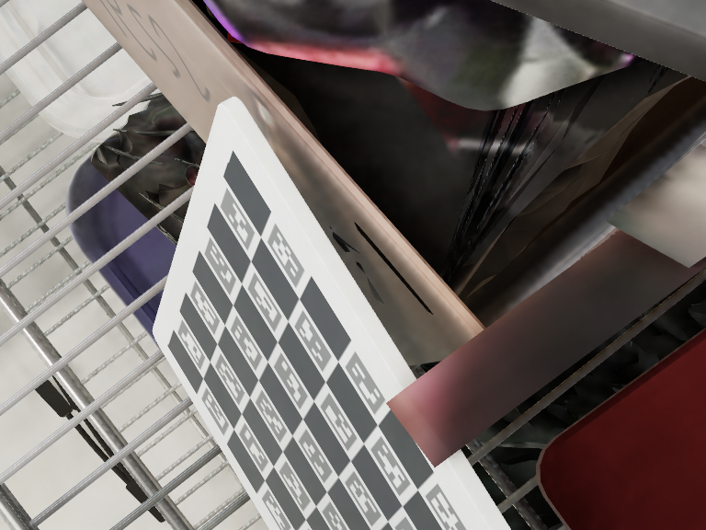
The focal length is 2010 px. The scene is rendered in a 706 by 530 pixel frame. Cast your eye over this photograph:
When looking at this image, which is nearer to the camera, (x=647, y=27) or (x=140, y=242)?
(x=647, y=27)

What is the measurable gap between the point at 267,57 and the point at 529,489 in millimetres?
225

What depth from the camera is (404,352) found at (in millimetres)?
691

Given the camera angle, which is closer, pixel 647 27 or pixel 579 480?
pixel 647 27

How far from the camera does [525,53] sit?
0.54 meters

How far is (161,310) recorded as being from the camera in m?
0.69

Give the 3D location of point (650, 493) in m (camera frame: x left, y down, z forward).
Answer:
(-0.085, 0.065, 0.574)

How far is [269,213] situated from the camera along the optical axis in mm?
535

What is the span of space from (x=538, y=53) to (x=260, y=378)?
0.480ft

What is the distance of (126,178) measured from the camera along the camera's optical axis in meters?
0.74

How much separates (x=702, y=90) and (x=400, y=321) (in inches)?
6.77

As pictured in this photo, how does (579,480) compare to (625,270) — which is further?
(579,480)

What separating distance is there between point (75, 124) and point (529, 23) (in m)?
0.65

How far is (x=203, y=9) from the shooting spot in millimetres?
573

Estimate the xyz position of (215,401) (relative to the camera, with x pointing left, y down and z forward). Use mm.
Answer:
(47, 46, 682)

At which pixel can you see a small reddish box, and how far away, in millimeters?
(483, 366), 506 millimeters

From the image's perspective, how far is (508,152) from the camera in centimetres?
57.2

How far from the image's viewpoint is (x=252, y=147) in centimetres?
52.3
